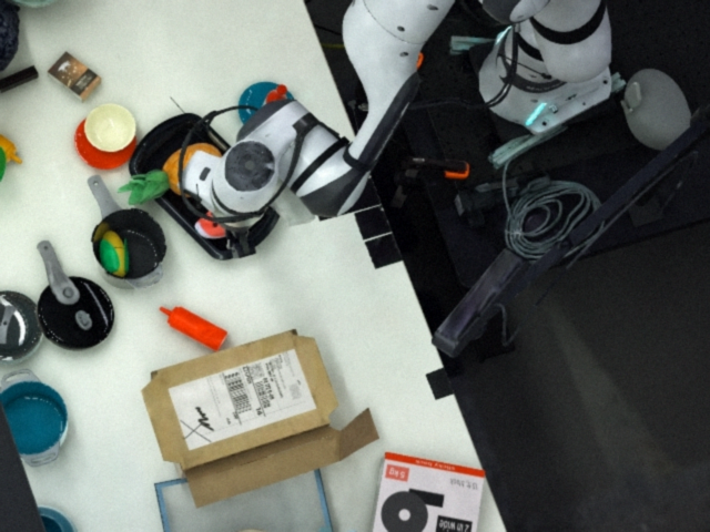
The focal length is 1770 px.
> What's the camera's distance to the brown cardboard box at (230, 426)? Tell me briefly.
Roughly 2.66 m.
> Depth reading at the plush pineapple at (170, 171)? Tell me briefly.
2.82 m.
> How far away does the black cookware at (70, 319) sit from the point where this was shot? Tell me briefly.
2.76 m or so.
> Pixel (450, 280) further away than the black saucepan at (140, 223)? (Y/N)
Y
